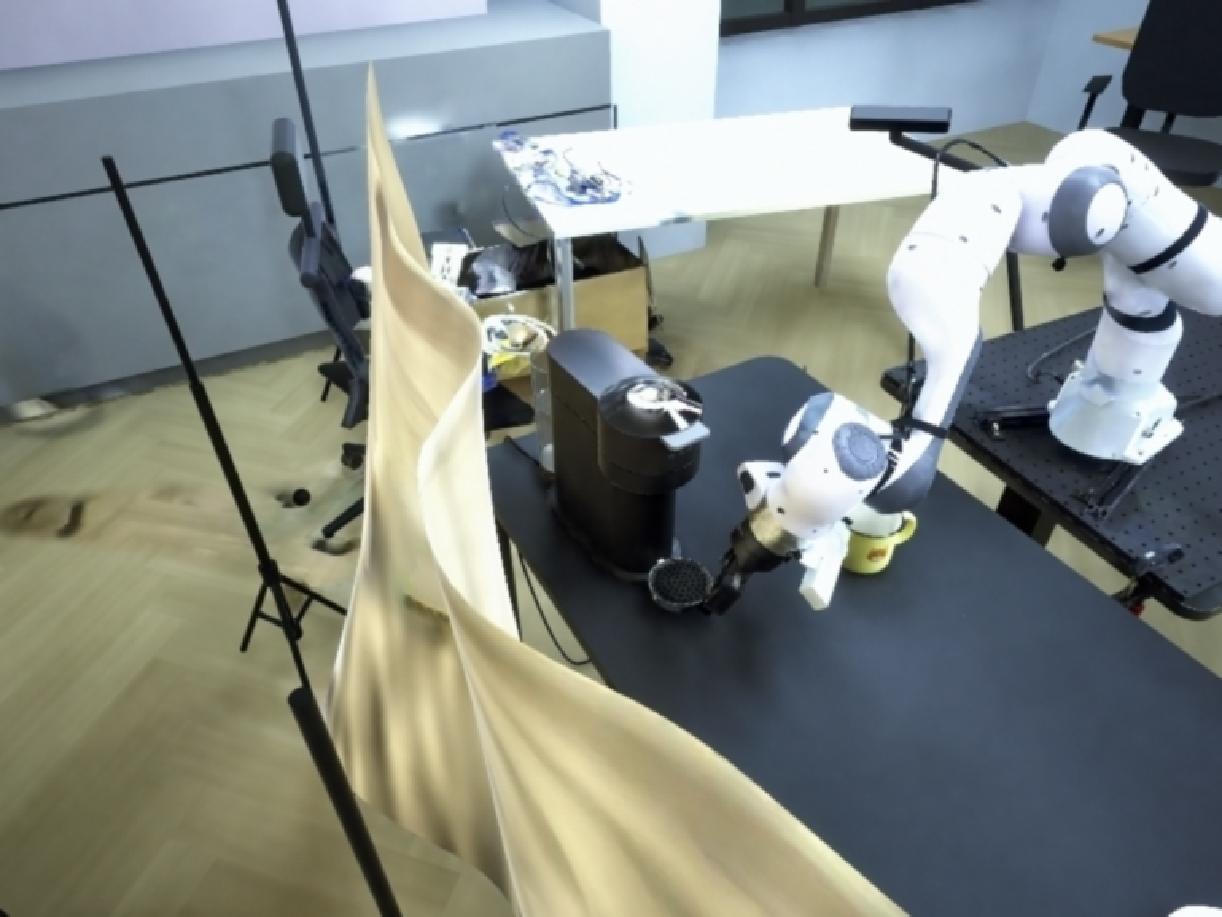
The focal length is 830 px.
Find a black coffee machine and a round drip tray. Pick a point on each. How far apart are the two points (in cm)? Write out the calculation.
Black coffee machine: at (643, 413), depth: about 103.9 cm
Round drip tray: at (669, 589), depth: about 117.2 cm
Offset across the image: about 24.5 cm
Depth offset = 117.2 - 103.9 = 13.3 cm
Total distance = sqrt(offset across the image^2 + depth offset^2) = sqrt(24.5^2 + 13.3^2) = 27.9 cm
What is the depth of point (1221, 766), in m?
0.991
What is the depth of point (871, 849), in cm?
92.0
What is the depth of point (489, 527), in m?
0.822
